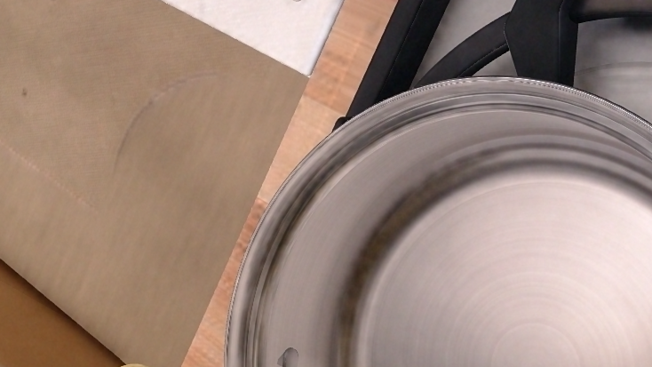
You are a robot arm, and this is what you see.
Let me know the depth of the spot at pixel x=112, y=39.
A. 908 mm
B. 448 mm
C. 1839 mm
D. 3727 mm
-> B
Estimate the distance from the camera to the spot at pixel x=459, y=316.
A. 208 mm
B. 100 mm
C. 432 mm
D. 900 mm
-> A
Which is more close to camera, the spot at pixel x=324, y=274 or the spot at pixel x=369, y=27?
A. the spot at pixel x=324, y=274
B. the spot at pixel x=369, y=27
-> A
